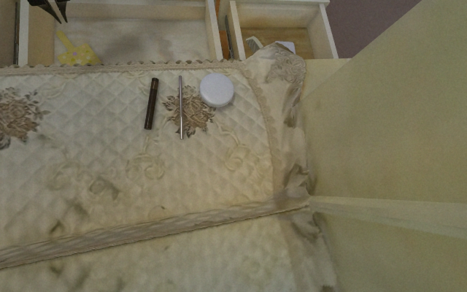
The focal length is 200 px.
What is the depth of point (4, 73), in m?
0.405
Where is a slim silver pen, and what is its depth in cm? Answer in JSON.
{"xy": [182, 131], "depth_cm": 43.9}
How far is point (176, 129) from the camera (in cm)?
44.6
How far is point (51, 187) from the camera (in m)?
0.380
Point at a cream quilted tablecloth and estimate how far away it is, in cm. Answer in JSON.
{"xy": [68, 114], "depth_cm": 41.1}
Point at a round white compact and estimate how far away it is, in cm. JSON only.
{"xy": [214, 84], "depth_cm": 45.1}
